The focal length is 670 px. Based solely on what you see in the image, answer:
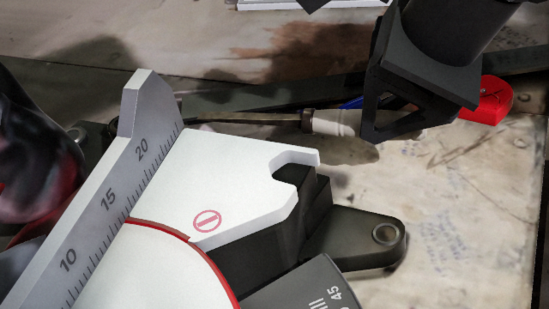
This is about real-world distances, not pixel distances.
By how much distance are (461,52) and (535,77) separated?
0.244 metres

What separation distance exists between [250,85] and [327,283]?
0.946 ft

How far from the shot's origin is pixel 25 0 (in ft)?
2.848

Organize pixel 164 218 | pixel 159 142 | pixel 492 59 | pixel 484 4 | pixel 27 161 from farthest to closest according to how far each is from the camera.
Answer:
pixel 492 59, pixel 159 142, pixel 164 218, pixel 27 161, pixel 484 4

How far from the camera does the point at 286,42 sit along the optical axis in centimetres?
72.0

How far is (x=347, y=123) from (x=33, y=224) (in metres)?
0.233

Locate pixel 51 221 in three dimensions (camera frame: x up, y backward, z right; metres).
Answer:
(-0.042, -0.427, -0.141)

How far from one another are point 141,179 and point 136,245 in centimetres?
5.0

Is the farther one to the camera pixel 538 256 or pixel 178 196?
pixel 538 256

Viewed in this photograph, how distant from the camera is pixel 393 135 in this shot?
0.489 m

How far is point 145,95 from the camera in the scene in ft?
1.481

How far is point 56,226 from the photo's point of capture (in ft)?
1.304

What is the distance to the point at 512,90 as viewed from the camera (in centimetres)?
59.3

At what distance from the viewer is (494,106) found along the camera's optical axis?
0.582 m

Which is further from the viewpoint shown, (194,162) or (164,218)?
(194,162)

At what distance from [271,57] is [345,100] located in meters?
0.113

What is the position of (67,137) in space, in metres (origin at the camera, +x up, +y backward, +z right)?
(0.011, -0.444, -0.137)

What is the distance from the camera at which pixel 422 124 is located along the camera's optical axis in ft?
1.520

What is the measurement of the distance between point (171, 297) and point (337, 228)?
15.4cm

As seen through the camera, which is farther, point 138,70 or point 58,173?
point 138,70

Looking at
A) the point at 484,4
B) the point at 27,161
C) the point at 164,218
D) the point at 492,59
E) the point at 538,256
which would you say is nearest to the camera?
the point at 484,4

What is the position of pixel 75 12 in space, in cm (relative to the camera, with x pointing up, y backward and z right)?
(17.5, -82.8, -24.4)

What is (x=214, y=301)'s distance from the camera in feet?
1.294
